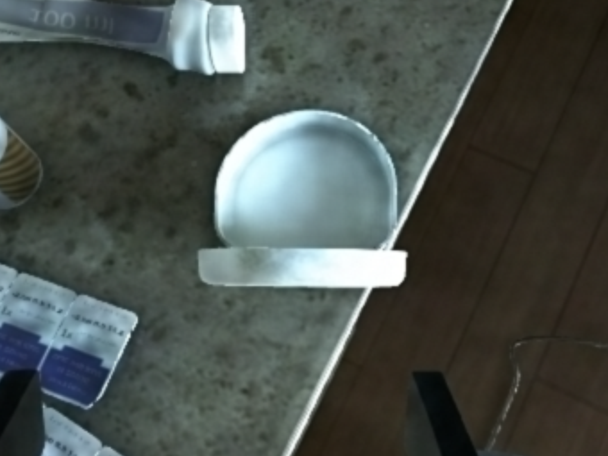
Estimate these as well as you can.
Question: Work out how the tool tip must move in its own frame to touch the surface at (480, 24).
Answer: 11.6 cm to the right, 7.0 cm up, 20.5 cm forward

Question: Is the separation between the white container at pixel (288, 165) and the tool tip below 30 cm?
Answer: yes

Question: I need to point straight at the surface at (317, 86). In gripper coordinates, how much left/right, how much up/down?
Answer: 3.6 cm to the right, 4.1 cm up

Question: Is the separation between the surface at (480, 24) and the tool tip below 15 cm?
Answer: no

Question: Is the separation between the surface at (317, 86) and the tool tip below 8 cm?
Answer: no

